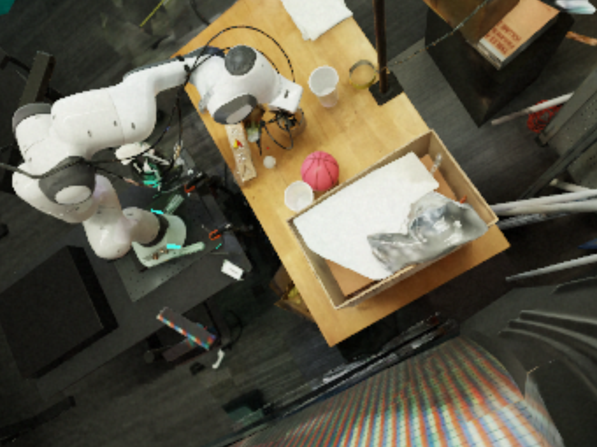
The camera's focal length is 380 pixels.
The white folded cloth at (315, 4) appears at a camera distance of 48.6 inches.
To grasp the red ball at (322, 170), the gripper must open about 4.2 inches.
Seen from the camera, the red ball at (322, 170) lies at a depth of 43.6 inches.
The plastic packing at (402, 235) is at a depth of 32.3 inches.
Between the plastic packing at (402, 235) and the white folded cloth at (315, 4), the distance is 36.0 inches.
